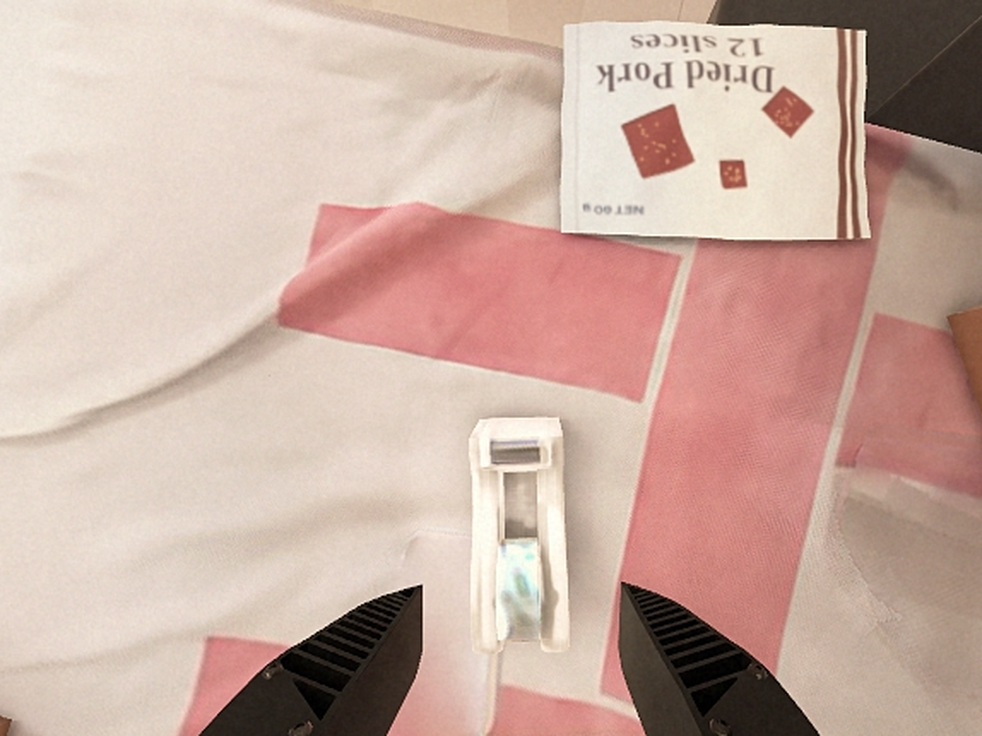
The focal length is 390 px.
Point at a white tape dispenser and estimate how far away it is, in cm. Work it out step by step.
Position in the image: (517, 449)
Opposite edges: (472, 535), (564, 535)
Apparent size = 564 - 472 = 92 px
Actual size ≈ 4.3 cm
Distance from the camera = focal length * actual size / apparent size = 390 * 4.3 / 92 = 18.2 cm
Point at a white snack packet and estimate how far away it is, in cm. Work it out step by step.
Position in the image: (686, 100)
Opposite edges: (561, 127), (863, 133)
Apparent size = sqrt((863 - 561)^2 + (133 - 127)^2) = 302 px
Actual size ≈ 17.3 cm
Distance from the camera = focal length * actual size / apparent size = 390 * 17.3 / 302 = 22.3 cm
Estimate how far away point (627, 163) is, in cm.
21.5
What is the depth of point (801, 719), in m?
0.077
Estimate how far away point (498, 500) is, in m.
0.191
